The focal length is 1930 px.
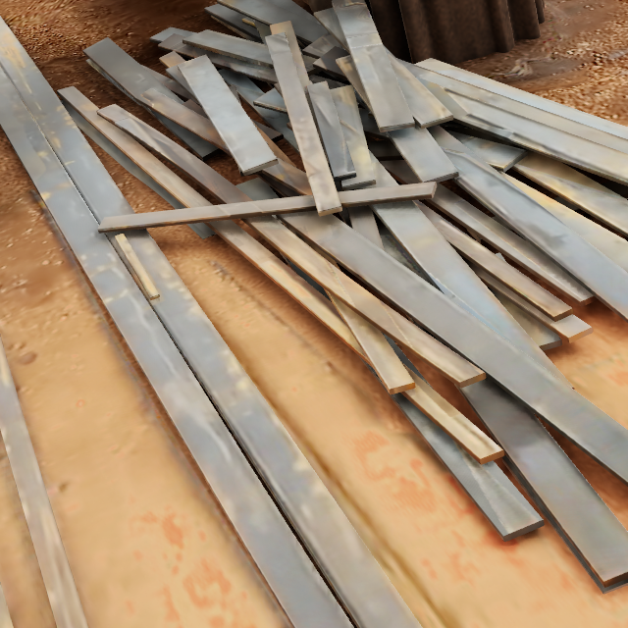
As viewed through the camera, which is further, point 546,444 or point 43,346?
point 43,346

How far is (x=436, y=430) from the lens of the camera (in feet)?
4.407

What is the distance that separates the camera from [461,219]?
1585 mm

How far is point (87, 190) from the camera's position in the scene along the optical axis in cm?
175.9

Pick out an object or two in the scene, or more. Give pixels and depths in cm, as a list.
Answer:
- narrow metal strip [22, 452]: 143.5 cm
- long narrow bar [304, 142]: 168.3 cm
- blue grey flat bar [208, 82]: 185.7 cm

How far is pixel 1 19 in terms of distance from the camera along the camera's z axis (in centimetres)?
214.8

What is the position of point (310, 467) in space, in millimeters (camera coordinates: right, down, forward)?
(-2, 106, 1327)

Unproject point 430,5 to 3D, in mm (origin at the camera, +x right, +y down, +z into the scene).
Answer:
(111, -294, 1837)

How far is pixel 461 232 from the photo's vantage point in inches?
60.83

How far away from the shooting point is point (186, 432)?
1.403m

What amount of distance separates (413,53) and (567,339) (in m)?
0.538

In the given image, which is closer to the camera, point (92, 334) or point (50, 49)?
point (92, 334)

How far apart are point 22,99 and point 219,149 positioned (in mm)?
276

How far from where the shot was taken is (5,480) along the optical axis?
4.662 feet

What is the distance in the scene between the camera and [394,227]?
1561mm

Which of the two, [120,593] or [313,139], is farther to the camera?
[313,139]

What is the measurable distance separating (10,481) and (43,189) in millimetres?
436

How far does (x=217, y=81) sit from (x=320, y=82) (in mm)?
129
